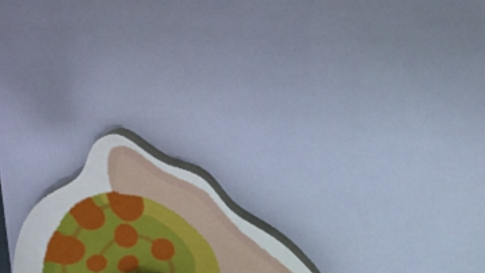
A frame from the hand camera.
1. Does the direction the gripper faces take it within 0.02 m of pixel (x=125, y=144)?
no
2. What forward advance puts the fingertips level with pixel (x=125, y=144)? Measure in meters.
0.035 m
3. Left or right of the gripper: pixel (x=131, y=166)?
left
4. What's the along-axis gap between the gripper tips and pixel (x=131, y=166)? Measure in meters.
0.035 m
